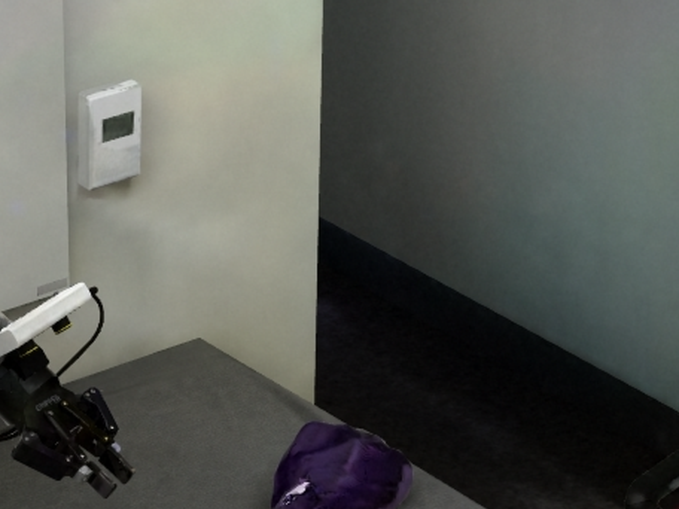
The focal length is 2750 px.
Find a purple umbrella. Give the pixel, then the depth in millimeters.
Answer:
(328, 508), 3113 millimeters

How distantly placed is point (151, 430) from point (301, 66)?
0.518m

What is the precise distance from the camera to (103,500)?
126.26 inches

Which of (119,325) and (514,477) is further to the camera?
(514,477)

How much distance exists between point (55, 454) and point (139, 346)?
707 mm

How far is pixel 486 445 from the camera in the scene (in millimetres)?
4780

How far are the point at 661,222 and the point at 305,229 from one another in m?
1.146

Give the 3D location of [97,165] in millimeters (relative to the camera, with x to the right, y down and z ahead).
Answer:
(-293, -107, 3333)

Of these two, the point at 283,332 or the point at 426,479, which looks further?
the point at 283,332

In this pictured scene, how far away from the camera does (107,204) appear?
3397mm

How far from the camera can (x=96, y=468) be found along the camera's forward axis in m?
2.835

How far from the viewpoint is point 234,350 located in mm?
3627

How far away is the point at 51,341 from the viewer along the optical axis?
341.8 cm

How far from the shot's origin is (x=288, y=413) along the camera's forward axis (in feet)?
11.169

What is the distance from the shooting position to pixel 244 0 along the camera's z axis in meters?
3.421

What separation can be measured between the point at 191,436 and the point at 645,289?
1529mm

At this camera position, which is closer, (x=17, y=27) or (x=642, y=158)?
(x=17, y=27)

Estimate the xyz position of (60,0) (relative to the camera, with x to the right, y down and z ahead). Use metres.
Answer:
(-0.328, -0.298, 3.235)
